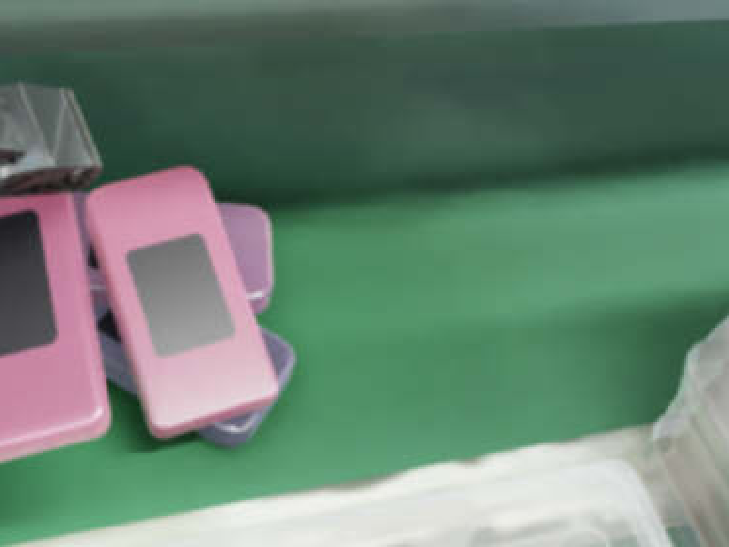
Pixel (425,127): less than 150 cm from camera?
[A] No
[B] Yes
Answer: B
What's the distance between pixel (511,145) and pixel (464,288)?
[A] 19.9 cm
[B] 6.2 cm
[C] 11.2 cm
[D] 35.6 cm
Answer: C
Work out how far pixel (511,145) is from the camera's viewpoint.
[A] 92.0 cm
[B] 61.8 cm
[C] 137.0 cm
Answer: B
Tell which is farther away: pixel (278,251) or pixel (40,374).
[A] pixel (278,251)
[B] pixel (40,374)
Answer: A
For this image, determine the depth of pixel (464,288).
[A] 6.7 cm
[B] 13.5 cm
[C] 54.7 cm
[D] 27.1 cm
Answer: C
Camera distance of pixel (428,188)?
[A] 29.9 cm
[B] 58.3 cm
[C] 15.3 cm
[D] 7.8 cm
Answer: B
